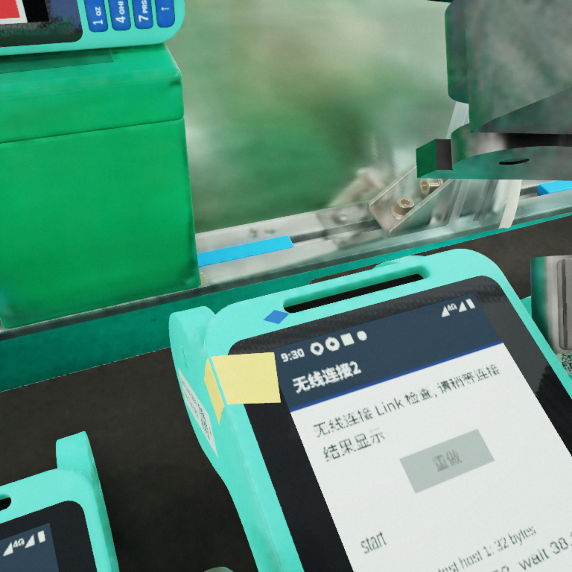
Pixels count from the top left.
Q1. am i right that the spot at pixel <30, 55> is further from camera than the spot at pixel <358, 526>
(yes/no)
A1. Yes.

Q2. is the spot at pixel <404, 58> behind the spot at pixel <205, 407> depth-wise
(yes/no)
A2. Yes.

Q3. Work out how far the spot at pixel <368, 487> is from the camera's viewpoint.
A3. 10.6 cm.

Q4. camera to the spot at pixel <203, 223> distance pls
A4. 33.2 cm.

Q5. Depth of the spot at pixel <86, 196> from the viewer?
A5. 23.4 cm.

Q6. What's the spatial distance between the spot at pixel <404, 58> and the spot at pixel <368, 487>?
A6. 47.3 cm.

